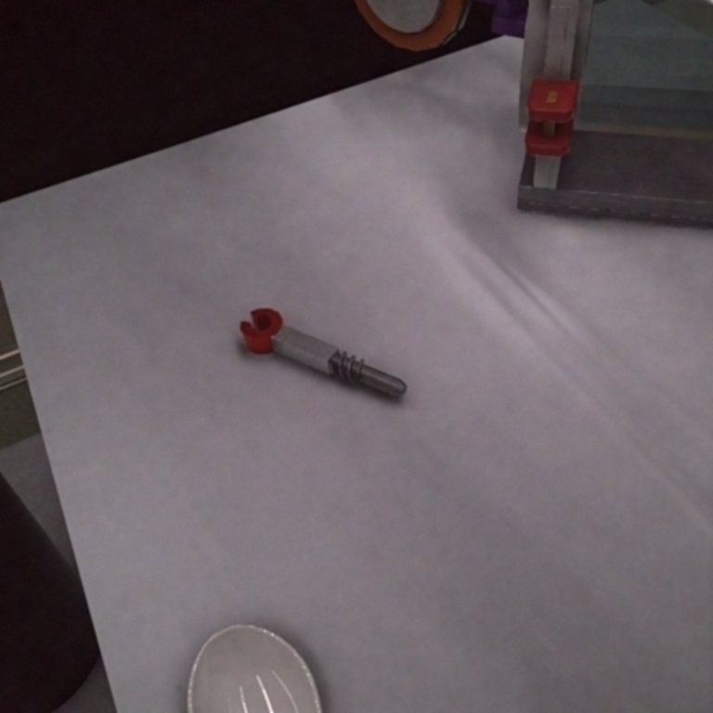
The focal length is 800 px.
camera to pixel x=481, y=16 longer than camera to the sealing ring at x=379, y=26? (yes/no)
Yes.
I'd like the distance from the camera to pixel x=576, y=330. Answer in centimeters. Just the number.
38.8
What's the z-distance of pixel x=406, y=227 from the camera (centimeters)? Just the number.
45.1
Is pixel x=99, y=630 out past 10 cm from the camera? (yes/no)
Yes.
